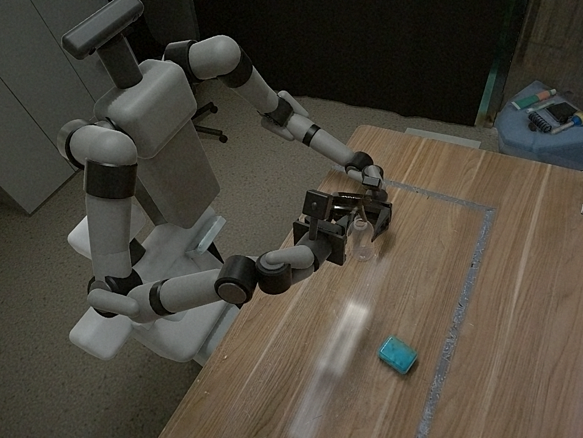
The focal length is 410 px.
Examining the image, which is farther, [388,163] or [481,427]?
[388,163]

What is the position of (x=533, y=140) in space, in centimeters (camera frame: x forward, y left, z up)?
(188.1, -111.1, 36.0)

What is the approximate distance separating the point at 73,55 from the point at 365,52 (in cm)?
205.7

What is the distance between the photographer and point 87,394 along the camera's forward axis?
1.848 metres

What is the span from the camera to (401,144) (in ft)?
4.193

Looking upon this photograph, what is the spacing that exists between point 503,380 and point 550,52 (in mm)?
1879

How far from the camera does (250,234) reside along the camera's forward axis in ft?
7.446

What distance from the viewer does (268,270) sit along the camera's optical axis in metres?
0.650

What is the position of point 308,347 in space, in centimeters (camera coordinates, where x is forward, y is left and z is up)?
(92.5, -3.9, -28.9)

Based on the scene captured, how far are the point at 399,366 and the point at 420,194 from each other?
50.0cm

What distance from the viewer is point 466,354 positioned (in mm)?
861

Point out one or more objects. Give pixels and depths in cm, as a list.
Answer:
- squeeze tube (537,98): 200.6 cm
- clear dispenser bottle (364,234): 95.7 cm
- black spray nozzle (344,207): 76.2 cm
- small turquoise block (403,353): 85.0 cm

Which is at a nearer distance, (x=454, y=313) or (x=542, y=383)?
(x=542, y=383)

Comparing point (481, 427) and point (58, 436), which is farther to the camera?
point (58, 436)

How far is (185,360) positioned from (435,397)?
71.2cm

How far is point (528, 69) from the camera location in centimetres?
214.0

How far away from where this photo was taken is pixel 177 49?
3.021 ft

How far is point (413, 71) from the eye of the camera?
7.812 ft
